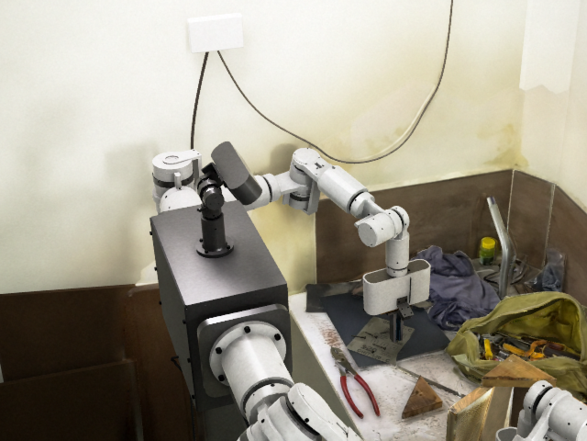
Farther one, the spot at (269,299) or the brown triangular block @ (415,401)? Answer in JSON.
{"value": "brown triangular block @ (415,401)"}
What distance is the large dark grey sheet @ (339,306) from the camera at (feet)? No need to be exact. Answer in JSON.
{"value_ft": 8}
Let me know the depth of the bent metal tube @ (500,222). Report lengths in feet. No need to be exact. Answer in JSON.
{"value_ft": 8}
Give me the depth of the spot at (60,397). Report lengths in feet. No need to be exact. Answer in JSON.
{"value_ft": 8}
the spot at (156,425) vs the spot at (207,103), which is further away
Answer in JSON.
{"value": "spot at (156,425)"}
